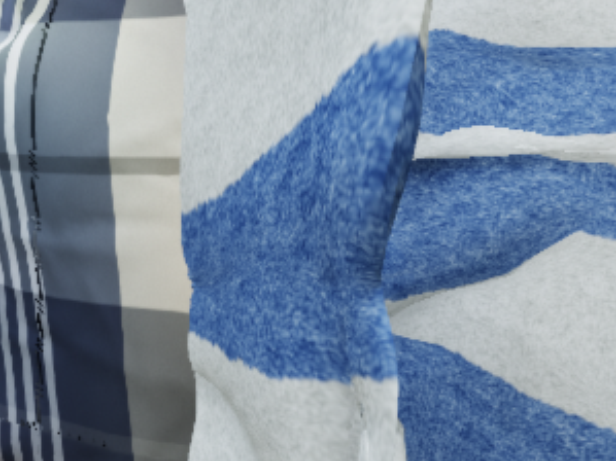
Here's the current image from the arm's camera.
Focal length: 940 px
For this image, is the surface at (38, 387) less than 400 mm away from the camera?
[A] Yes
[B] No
[B]

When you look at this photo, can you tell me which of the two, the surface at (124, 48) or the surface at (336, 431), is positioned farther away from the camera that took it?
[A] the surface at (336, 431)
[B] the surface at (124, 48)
[B]

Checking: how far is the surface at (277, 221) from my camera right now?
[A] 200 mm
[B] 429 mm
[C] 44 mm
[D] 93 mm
[A]

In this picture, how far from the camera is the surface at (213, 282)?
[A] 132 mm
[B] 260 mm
[B]

